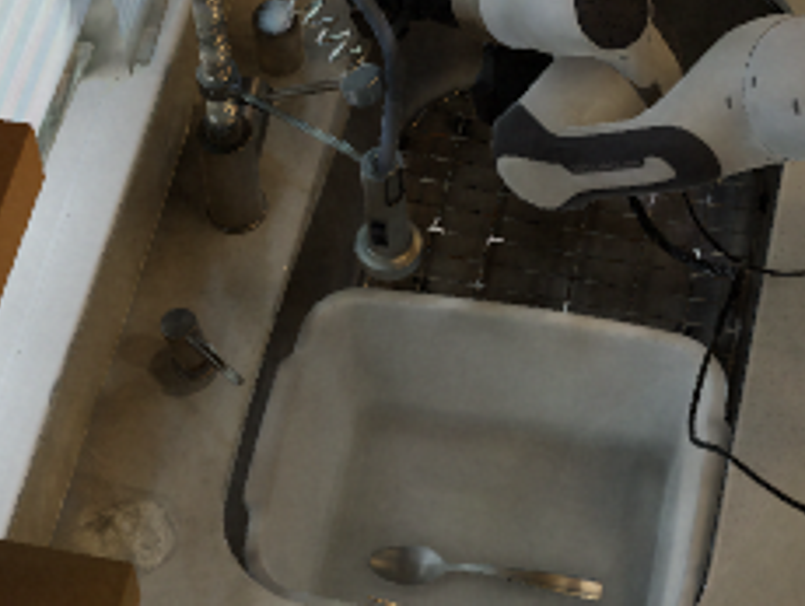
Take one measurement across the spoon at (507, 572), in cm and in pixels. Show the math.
Physical span ≈ 19.6 cm
Edges: (371, 562), (594, 579)
Span in pixels = √((594 − 371)² + (579 − 562)²) = 224 px
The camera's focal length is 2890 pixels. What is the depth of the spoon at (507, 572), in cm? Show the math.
Depth = focal length × physical span ÷ span in pixels = 2890 × 19.6 ÷ 224 = 252.9 cm
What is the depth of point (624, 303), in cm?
273.7
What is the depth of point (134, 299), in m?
2.459
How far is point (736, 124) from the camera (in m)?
2.170
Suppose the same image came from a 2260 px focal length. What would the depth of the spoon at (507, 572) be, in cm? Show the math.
Depth = focal length × physical span ÷ span in pixels = 2260 × 19.6 ÷ 224 = 197.8 cm
